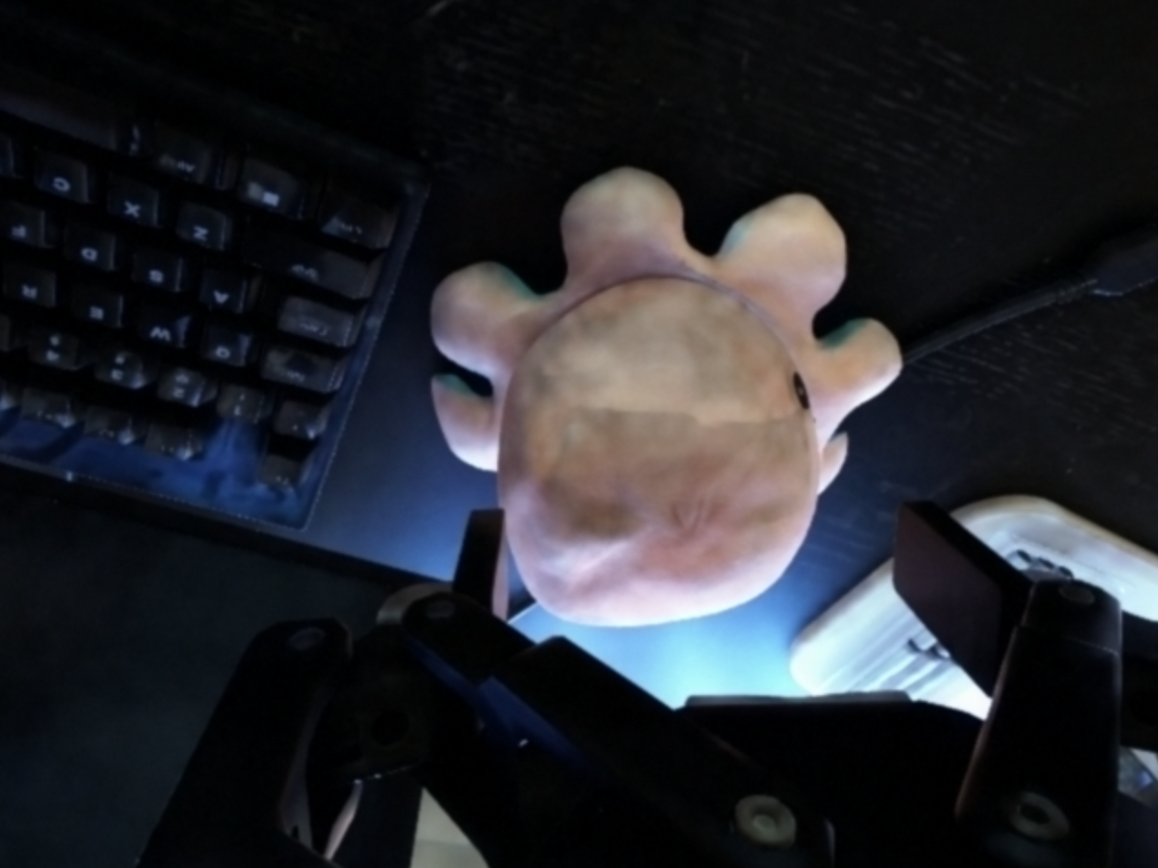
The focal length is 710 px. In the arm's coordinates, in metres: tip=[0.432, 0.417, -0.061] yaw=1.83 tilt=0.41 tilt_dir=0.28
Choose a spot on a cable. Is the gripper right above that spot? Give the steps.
Cable: pixel (1140, 264)
Spot straight below the gripper: (678, 470)
Gap right in the image ≈ 0.182 m
Gap up in the image ≈ 0.009 m
Image right, in the arm's axes = (cos(yaw), sin(yaw)) = (cos(1.83), sin(1.83)) = (-0.256, 0.967)
Image up, in the arm's axes = (-sin(yaw), cos(yaw)) = (-0.967, -0.256)
Move = gap right * image right + gap up * image up = 0.182 * (-0.256, 0.967) + 0.009 * (-0.967, -0.256) = (-0.055, 0.174) m
Goal = tip + move = (0.432, 0.417) + (-0.055, 0.174) = (0.377, 0.591) m
Distance to move = sqrt((-0.055)^2 + 0.174^2) = 0.182 m
Lined up (within 0.02 m)? 0.182 >= 0.02, so no
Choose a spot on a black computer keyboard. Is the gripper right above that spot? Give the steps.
Black computer keyboard: pixel (148, 242)
Spot straight below the gripper: (678, 470)
Gap right in the image ≈ -0.152 m
Gap up in the image ≈ 0.034 m
Image right, in the arm's axes = (cos(yaw), sin(yaw)) = (cos(1.83), sin(1.83)) = (-0.256, 0.967)
Image up, in the arm's axes = (-sin(yaw), cos(yaw)) = (-0.967, -0.256)
Move = gap right * image right + gap up * image up = -0.152 * (-0.256, 0.967) + 0.034 * (-0.967, -0.256) = (0.006, -0.156) m
Goal = tip + move = (0.432, 0.417) + (0.006, -0.156) = (0.438, 0.261) m
Distance to move = sqrt(0.006^2 + (-0.156)^2) = 0.156 m
Lined up (within 0.02 m)? 0.156 >= 0.02, so no
